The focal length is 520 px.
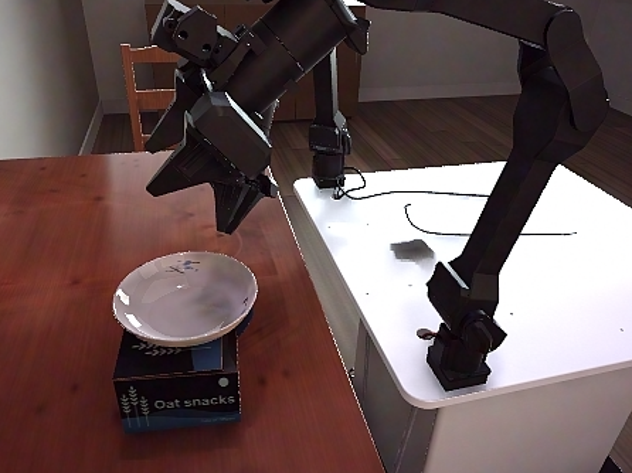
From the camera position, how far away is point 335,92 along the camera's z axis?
41.03 inches

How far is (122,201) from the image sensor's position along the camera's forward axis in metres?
1.107

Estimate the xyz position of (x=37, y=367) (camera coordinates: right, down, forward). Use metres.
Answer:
(-0.379, 0.178, 0.703)

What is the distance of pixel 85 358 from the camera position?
2.360 ft

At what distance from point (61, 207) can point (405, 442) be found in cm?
87.8

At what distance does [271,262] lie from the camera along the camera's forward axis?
3.070 feet

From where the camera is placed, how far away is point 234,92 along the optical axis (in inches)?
16.11

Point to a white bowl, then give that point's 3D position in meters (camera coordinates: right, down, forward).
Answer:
[216, 285], at (-0.138, 0.067, 0.711)

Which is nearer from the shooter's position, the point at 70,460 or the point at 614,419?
the point at 70,460

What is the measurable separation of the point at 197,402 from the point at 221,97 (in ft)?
1.289

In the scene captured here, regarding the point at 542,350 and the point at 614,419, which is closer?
the point at 542,350

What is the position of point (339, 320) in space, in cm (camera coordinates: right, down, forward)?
(8.7, 31.4, 192.5)

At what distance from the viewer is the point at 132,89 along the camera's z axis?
5.538 feet

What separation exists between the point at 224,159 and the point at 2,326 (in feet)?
1.930

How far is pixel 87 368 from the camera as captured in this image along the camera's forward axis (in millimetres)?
704

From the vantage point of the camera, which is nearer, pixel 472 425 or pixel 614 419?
pixel 472 425

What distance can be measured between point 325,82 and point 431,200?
360mm

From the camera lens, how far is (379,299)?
851mm
